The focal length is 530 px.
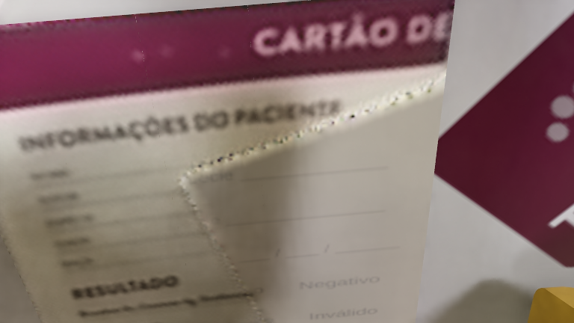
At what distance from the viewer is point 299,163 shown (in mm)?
88

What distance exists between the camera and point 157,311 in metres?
0.11

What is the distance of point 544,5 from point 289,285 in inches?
2.60

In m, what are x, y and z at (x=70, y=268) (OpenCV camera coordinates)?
(-0.040, 0.019, 0.097)

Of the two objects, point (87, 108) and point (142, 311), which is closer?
point (87, 108)

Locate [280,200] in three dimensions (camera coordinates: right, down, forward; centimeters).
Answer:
(-0.1, 0.7, 9.2)

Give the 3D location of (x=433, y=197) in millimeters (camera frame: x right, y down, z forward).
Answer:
(26, 6, 96)

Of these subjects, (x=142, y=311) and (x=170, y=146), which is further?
(x=142, y=311)

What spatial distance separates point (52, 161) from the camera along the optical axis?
8.4cm

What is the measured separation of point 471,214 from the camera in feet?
0.32

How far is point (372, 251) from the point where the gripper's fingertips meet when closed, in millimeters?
24

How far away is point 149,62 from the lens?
0.08 meters

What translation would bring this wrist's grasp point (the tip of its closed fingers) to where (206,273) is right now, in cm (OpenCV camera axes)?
(-1.2, -0.8, 0.6)

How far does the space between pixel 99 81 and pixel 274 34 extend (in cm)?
2.6

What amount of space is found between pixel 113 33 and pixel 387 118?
0.141ft

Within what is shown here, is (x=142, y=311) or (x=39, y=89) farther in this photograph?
(x=142, y=311)

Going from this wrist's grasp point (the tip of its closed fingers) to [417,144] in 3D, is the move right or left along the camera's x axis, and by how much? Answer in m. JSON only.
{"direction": "right", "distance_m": 0.025}

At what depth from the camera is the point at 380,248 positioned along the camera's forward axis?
0.331 feet

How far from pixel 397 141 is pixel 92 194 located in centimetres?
5.1

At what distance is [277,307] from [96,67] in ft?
0.20

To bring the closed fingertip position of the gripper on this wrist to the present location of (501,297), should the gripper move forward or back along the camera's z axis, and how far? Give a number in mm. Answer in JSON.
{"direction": "forward", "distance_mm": 19}

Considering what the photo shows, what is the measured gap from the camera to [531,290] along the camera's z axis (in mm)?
113

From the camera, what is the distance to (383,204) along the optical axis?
0.311 feet

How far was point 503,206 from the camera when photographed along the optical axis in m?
0.10

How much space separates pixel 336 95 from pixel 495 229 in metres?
0.04
